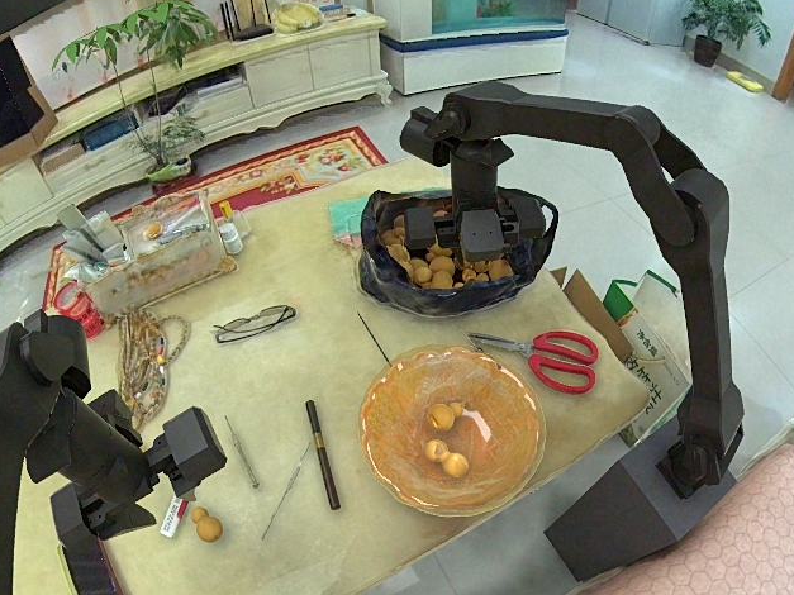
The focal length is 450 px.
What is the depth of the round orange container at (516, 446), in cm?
52.7
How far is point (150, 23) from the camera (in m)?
1.248
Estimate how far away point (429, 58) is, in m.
2.010
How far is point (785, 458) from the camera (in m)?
0.616
